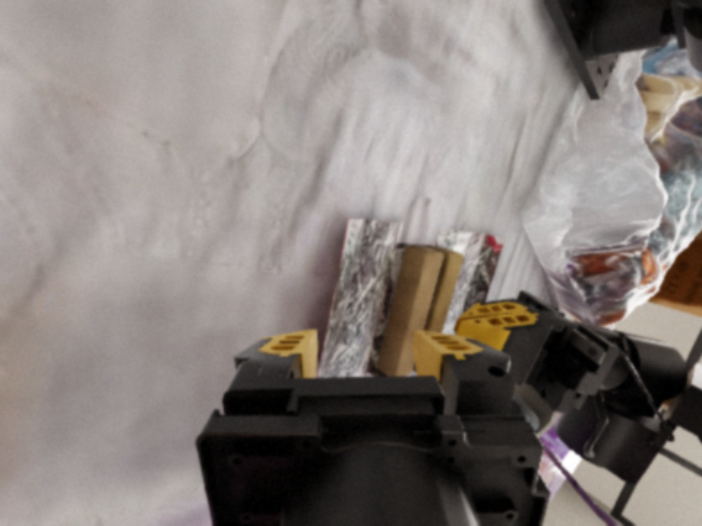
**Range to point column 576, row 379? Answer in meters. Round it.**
0.24 meters

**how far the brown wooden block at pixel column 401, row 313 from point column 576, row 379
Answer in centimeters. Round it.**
14 centimeters

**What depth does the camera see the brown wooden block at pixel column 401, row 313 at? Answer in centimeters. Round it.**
26 centimeters

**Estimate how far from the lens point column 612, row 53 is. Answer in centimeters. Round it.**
30 centimeters

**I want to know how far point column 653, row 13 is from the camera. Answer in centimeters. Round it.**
26 centimeters

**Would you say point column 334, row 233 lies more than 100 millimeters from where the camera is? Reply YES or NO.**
YES

